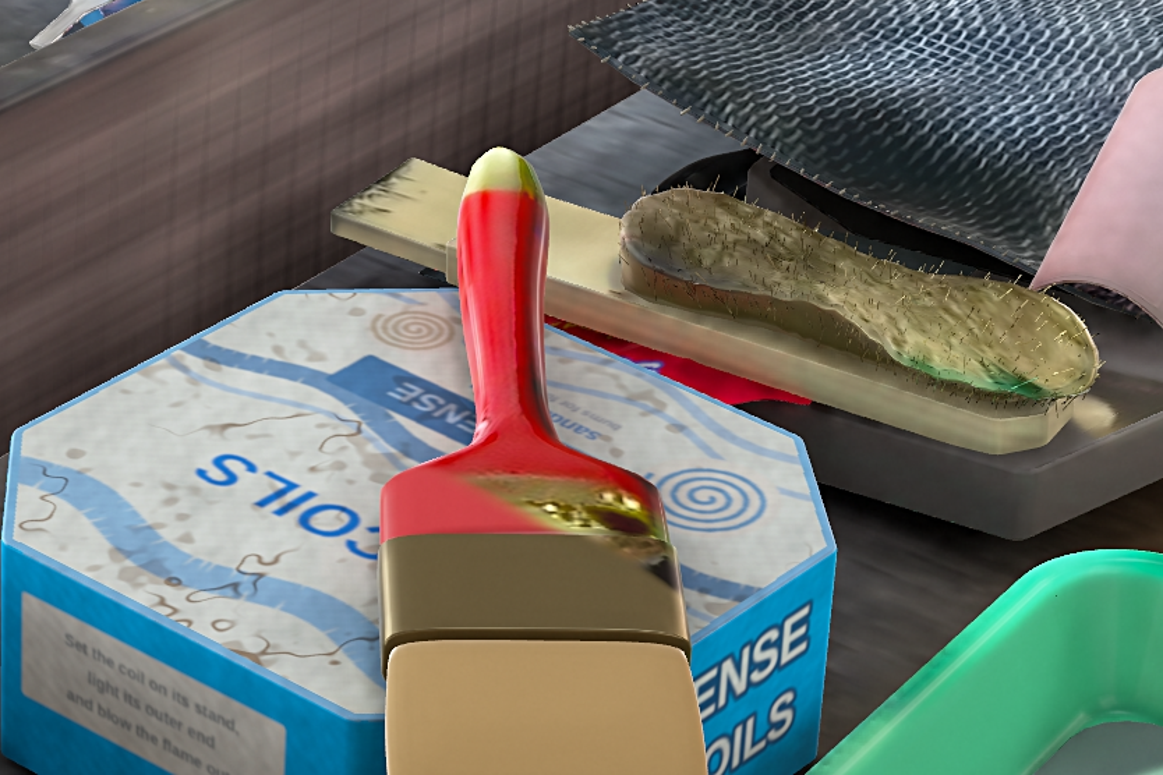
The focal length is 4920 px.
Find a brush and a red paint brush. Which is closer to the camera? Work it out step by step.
Brush: pixel (971, 374), depth ~ 92.4 cm
Red paint brush: pixel (548, 545), depth ~ 83.1 cm
Comparison: 83.1 < 92.4
Answer: red paint brush
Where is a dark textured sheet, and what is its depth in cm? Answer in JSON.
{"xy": [1022, 49], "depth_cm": 106.8}
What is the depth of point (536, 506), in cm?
84.3
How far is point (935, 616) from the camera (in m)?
0.93
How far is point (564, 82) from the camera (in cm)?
112.4
